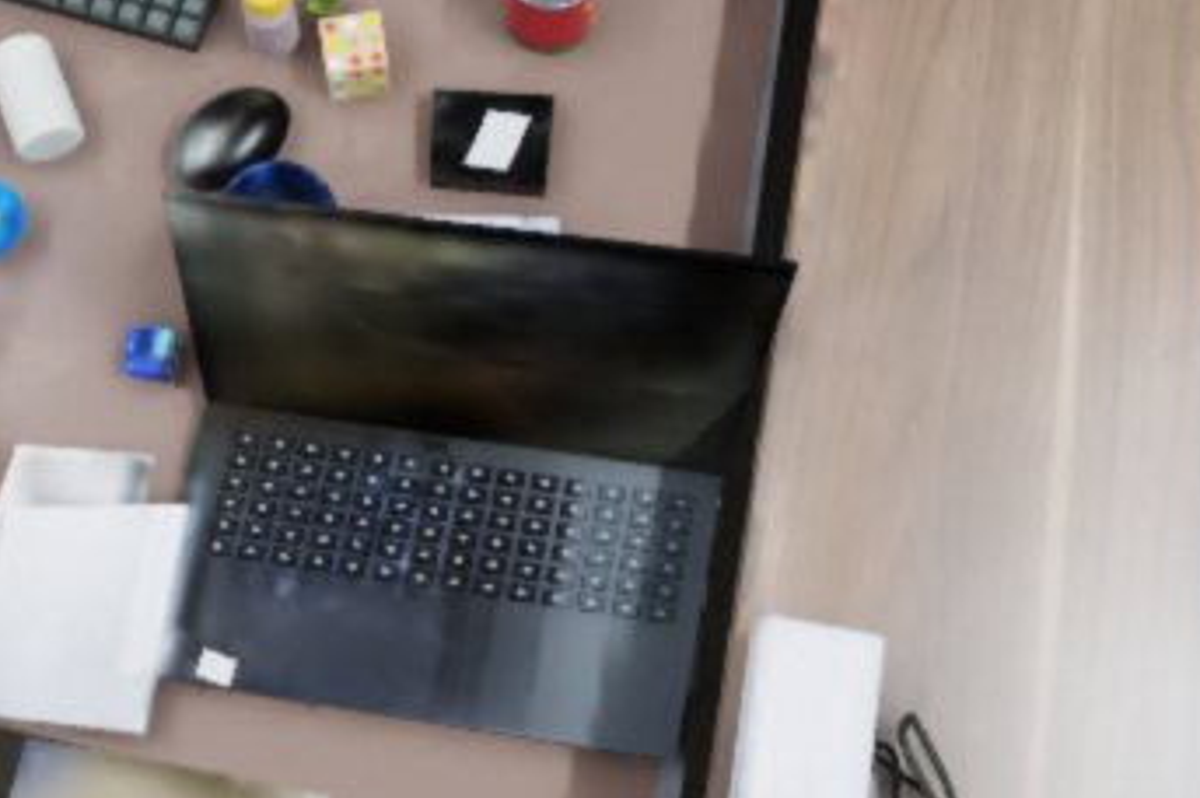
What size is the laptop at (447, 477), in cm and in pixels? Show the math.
True size ≈ 35.1 cm
Opposite edges: (192, 448), (716, 509)
Apparent size = √((716 - 192)² + (509 - 448)²) = 528 px
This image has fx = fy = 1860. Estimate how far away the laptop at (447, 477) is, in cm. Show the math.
Distance = focal length · true size / apparent size = 1860 · 35.1 / 528 = 123.6 cm
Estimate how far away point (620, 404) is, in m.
1.202
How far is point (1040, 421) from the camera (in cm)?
113.5
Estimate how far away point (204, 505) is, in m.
1.240
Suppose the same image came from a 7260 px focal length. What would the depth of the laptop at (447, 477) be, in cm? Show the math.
Distance = focal length · true size / apparent size = 7260 · 35.1 / 528 = 482.6 cm
